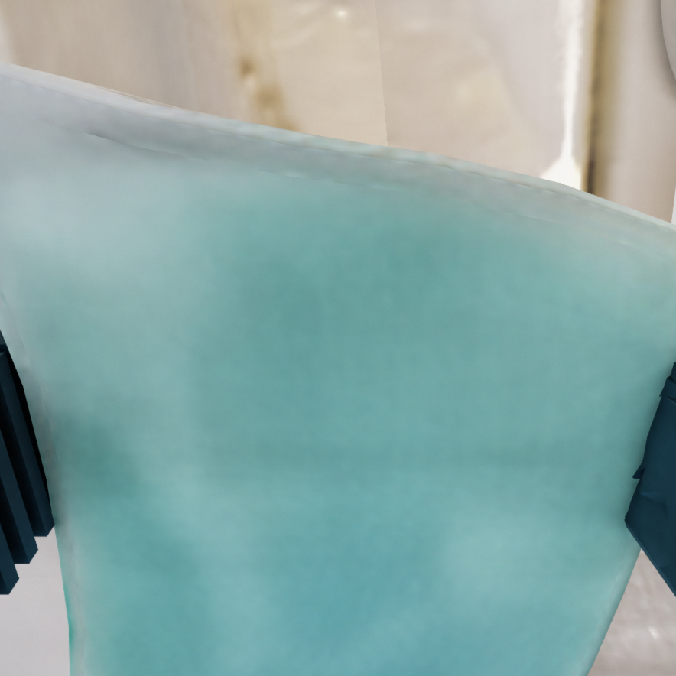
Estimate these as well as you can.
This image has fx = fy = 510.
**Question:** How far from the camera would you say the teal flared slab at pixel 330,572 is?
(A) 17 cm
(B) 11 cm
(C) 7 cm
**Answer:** C

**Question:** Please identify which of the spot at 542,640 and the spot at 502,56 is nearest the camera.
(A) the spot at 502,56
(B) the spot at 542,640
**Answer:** B

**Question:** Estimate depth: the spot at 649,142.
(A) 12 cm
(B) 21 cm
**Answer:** B

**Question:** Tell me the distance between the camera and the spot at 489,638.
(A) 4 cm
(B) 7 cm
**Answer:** B

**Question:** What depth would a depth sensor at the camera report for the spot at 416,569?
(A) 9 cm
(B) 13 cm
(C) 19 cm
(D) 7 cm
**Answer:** D

